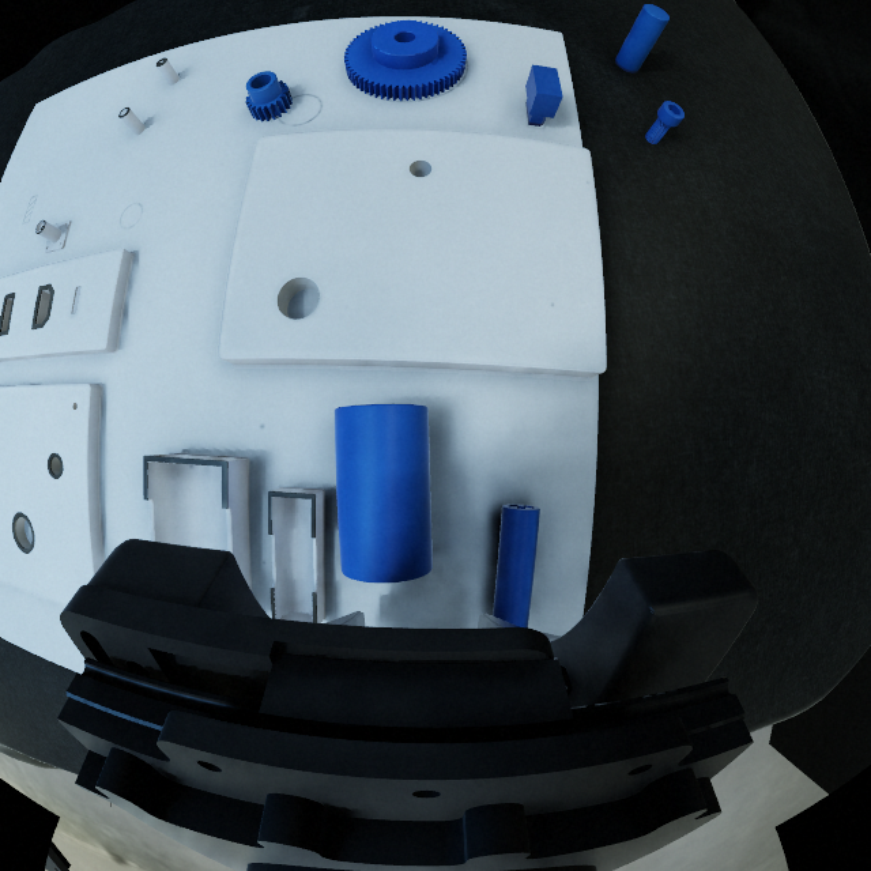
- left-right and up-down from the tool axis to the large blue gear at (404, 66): Left by 0.3 inches / up by 8.8 inches
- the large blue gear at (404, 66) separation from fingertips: 9.8 inches
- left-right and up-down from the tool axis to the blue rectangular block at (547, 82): Right by 2.2 inches / up by 8.2 inches
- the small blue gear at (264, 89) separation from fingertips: 9.6 inches
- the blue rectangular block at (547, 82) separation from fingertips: 9.2 inches
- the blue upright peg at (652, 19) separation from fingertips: 12.5 inches
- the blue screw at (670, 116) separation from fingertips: 10.2 inches
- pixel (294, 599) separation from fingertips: 2.1 inches
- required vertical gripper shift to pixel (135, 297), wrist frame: Up by 4.6 inches
